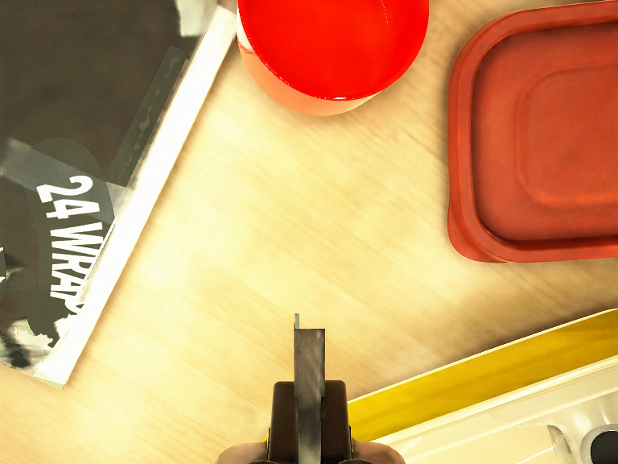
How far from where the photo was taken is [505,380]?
0.217 metres

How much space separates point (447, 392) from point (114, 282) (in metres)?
0.166

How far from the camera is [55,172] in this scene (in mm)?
233

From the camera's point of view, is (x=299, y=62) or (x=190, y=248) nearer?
(x=299, y=62)

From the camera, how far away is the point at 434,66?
230mm

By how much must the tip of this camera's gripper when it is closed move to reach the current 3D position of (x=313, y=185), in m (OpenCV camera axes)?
(0.002, -0.075, 0.095)

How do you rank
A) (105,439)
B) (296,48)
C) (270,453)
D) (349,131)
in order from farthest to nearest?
(105,439), (349,131), (296,48), (270,453)

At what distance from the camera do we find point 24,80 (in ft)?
0.736

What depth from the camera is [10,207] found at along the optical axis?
0.237 m

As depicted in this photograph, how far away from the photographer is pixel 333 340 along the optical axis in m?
0.258

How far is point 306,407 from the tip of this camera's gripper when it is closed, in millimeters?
13

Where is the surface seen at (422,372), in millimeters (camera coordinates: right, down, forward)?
(60, 74, 262)

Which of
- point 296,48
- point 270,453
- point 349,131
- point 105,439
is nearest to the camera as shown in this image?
point 270,453

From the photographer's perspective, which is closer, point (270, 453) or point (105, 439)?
point (270, 453)

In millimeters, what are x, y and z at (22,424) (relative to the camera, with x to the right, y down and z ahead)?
(-153, 102, 266)

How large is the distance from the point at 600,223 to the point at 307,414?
0.188 metres

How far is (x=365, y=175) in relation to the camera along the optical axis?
240 mm

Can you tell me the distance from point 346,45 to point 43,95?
0.455 ft

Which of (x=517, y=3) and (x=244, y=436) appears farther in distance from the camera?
(x=244, y=436)

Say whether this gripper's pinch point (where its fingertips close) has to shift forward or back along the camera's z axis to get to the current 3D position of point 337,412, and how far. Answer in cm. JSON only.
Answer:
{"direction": "back", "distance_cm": 2.0}

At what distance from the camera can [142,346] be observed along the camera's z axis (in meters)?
0.257

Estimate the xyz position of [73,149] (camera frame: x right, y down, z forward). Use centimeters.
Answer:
(-10.9, -3.8, 23.1)

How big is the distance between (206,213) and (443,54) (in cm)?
13.4

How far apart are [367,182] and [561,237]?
9.9 centimetres

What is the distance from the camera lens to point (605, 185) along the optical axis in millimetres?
240

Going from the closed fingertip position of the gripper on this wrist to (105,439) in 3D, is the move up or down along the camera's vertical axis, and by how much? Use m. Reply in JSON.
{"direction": "down", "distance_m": 0.059}

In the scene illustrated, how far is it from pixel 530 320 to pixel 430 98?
12.4 centimetres
